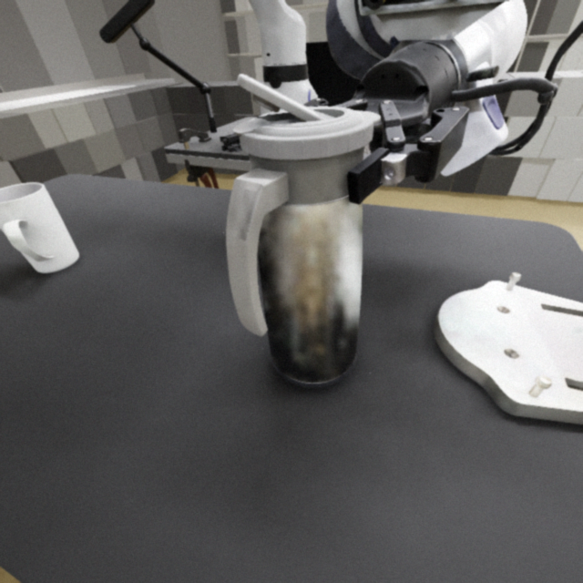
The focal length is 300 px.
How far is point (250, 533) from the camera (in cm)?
22.5
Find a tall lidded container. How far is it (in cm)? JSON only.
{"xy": [295, 195], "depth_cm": 18.8}
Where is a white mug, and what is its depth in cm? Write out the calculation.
Pixel: (49, 240)
Endpoints: (9, 240), (60, 215)
Apparent span = √((60 − 9)² + (240 − 215)²) = 57 px
True span ≈ 9.2 cm
Depth = focal length × true span ÷ apparent span = 300 × 9.2 ÷ 57 = 48.4 cm
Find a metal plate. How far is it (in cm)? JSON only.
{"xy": [545, 382], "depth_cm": 25.9}
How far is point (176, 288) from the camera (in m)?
0.46
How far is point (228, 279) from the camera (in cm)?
47.1
